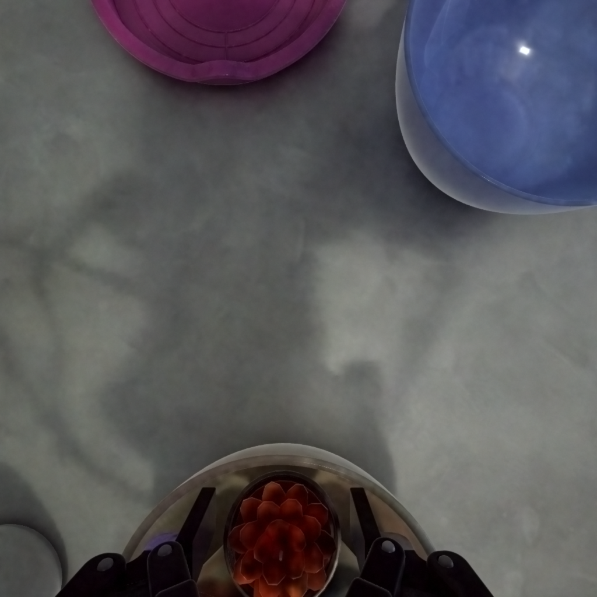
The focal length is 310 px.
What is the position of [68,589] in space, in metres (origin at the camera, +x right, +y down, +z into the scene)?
(-0.072, 0.091, 0.098)

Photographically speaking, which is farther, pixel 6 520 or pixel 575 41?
pixel 6 520

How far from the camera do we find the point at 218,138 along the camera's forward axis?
21.4 centimetres

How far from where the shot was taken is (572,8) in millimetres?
180

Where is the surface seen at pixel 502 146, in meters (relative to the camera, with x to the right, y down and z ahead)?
(0.136, -0.102, 0.208)

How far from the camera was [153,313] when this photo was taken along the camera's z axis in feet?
0.692

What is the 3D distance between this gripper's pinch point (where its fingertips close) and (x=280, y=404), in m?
0.056

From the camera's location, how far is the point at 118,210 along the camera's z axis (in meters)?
0.213

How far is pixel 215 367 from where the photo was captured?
0.210m

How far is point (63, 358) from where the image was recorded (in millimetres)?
210

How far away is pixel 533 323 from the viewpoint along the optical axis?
0.210m

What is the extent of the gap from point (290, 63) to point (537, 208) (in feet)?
0.546

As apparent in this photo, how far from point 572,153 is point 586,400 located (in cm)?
16.0

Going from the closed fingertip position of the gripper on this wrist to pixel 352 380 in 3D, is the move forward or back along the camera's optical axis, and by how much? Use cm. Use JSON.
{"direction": "forward", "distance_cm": 4.4}

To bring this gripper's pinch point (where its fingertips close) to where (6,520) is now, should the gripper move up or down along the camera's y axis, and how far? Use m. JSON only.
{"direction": "down", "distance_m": 0.042}

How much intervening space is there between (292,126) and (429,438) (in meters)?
0.231

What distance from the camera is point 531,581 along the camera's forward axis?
20.5 centimetres

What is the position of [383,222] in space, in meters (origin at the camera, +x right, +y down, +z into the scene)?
(0.058, -0.052, 0.212)

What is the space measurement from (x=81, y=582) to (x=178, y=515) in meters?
0.070

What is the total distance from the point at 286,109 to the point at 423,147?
10.7 cm

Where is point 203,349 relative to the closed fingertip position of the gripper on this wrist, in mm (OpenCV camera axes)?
(-57, -71, 45)

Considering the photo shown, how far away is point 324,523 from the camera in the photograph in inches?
5.46

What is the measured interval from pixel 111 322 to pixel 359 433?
0.183 m
